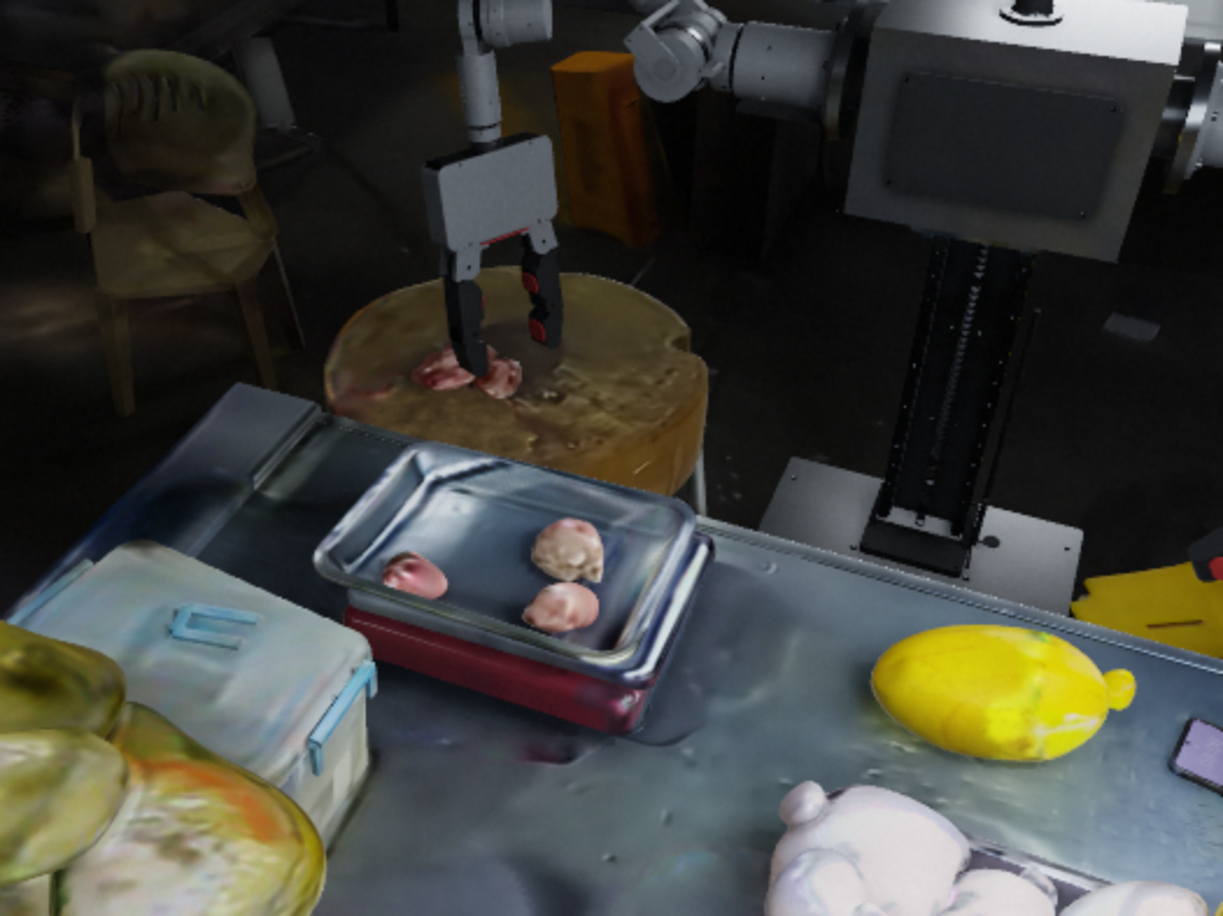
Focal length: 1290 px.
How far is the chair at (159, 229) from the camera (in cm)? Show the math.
Real span ≈ 47.4 cm
Endpoints: (88, 244), (270, 206)
Span in the image = √((270 - 88)² + (244 - 206)²) = 186 px
Distance = focal length · real span / span in the image = 1290 · 47.4 / 186 = 328.7 cm
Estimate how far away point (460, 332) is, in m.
1.742
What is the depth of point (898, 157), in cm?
154.0
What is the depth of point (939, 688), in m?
1.307
